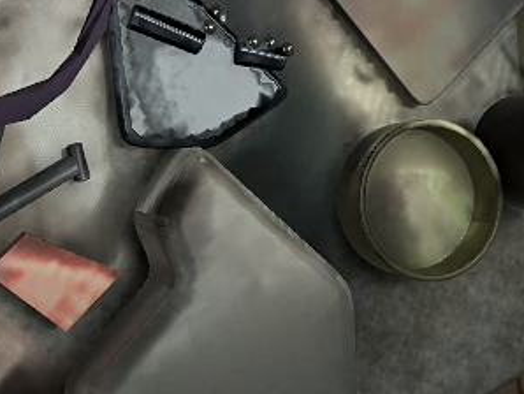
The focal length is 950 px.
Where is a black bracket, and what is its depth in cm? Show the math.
Location: (155, 30)
Endpoints: (110, 66), (284, 66)
Apparent size = 284 - 110 = 174 px
Real size: about 6.5 cm
Depth = focal length * real size / apparent size = 950 * 6.5 / 174 = 35.5 cm
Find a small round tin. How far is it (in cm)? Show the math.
Location: (433, 231)
Endpoints: (335, 199), (502, 199)
Apparent size = 502 - 335 = 167 px
Real size: about 6.4 cm
Depth = focal length * real size / apparent size = 950 * 6.4 / 167 = 36.4 cm
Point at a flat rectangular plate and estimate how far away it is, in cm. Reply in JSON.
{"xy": [431, 16], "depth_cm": 37.9}
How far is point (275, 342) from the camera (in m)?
0.312
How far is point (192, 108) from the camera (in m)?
0.346
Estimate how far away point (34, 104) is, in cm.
18.6
